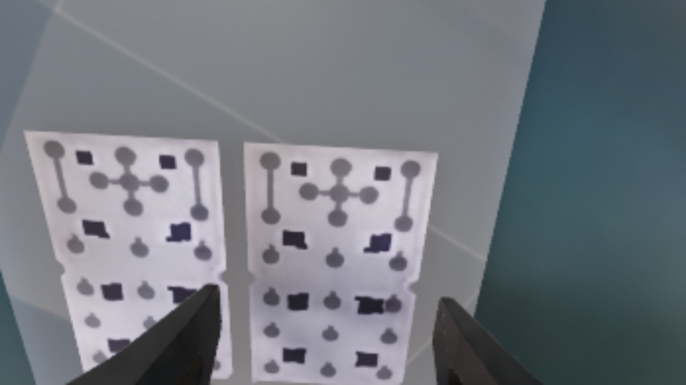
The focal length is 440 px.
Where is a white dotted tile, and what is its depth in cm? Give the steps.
Position in the image: (348, 230)
Opposite edges: (248, 262), (418, 271)
Size in pixels = √((418 - 248)² + (271 - 262)²) = 170 px
Physical size ≈ 4.4 cm
Depth = focal length × physical size / size in pixels = 440 × 4.4 / 170 = 11.4 cm
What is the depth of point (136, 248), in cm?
11.3
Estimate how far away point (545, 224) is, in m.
0.112
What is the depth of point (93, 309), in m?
0.121
